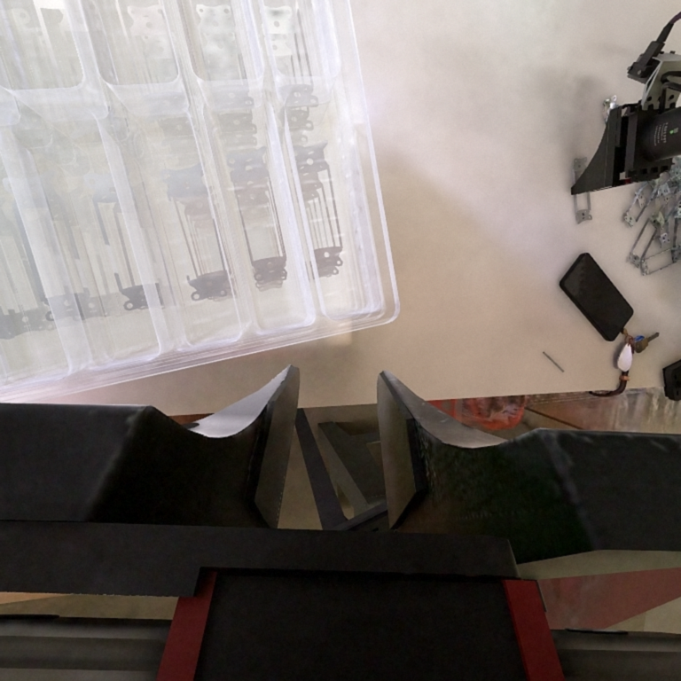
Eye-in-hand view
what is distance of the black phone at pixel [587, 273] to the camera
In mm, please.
Depth: 542mm.
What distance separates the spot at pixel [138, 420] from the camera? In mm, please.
Roughly 34mm.
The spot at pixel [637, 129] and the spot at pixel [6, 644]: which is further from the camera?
I'd go with the spot at pixel [637, 129].
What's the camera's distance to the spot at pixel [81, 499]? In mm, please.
Looks like 29mm.
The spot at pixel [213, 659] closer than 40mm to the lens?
Yes.
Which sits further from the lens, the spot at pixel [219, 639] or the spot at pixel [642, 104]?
It's the spot at pixel [642, 104].
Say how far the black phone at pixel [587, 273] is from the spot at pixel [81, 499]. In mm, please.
I'd say 698mm.
